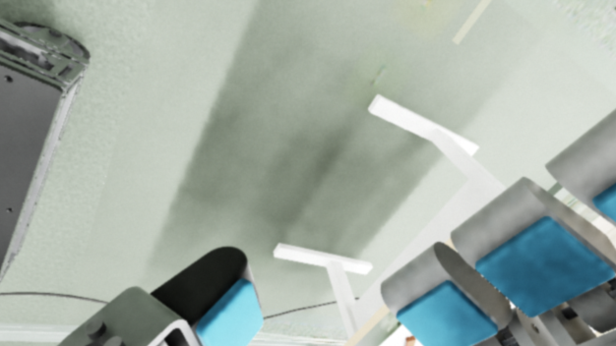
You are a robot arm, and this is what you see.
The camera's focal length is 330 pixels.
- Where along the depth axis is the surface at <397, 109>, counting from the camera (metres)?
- about 1.027 metres
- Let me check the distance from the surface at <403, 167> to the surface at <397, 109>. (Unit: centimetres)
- about 27.0 centimetres
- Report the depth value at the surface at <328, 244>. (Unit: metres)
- about 1.381 metres
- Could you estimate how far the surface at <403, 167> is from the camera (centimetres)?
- about 121.7 centimetres
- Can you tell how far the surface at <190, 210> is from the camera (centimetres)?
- about 112.7 centimetres
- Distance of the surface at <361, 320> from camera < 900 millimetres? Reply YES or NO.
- NO
